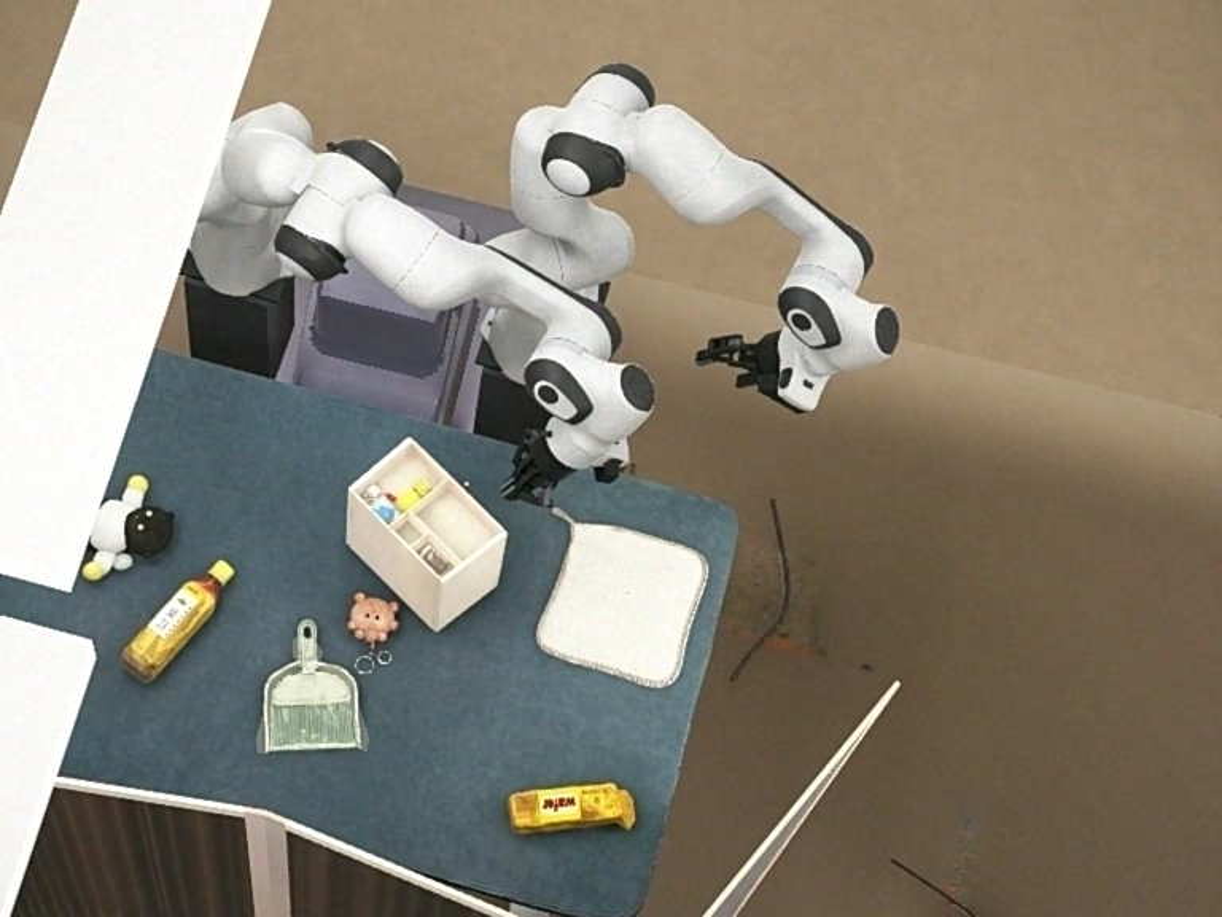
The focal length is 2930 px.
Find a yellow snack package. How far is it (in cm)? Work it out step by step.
Location: (549, 809)
Edge pixels: (509, 811), (632, 805)
Size in pixels = sqrt((632 - 509)**2 + (811 - 805)**2) = 123 px
Real size ~ 18.9 cm
Depth = focal length * real size / size in pixels = 2930 * 18.9 / 123 = 450.2 cm
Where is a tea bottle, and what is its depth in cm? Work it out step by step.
Location: (199, 604)
Edge pixels: (131, 673), (216, 578)
Size in pixels = sqrt((216 - 131)**2 + (673 - 578)**2) = 127 px
Real size ~ 19.4 cm
Depth = focal length * real size / size in pixels = 2930 * 19.4 / 127 = 447.6 cm
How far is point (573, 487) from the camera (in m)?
4.645
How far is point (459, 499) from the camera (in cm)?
439.8
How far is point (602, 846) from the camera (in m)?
4.447
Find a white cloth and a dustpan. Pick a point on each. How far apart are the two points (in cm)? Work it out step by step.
White cloth: at (651, 636), depth ~ 456.6 cm
Dustpan: at (312, 693), depth ~ 446.7 cm
Gap in the image plane ~ 52.4 cm
Depth gap = 456.6 - 446.7 = 9.9 cm
Distance = sqrt(gap in the image plane**2 + depth gap**2) = sqrt(52.4**2 + 9.9**2) = 53.3 cm
